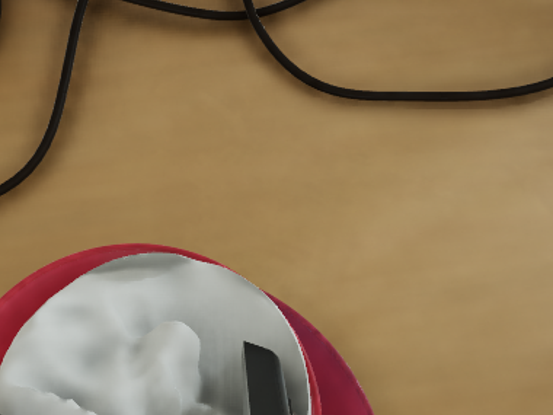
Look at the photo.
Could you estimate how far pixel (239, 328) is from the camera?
around 188 millimeters

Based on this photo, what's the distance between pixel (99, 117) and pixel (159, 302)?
around 179 millimeters

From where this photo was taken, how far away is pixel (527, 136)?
around 367 millimeters

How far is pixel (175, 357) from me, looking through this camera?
around 173 millimeters

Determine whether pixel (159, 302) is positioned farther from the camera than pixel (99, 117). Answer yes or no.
no

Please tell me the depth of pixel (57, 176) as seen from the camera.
around 346 millimeters

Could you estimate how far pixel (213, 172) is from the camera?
around 351 millimeters

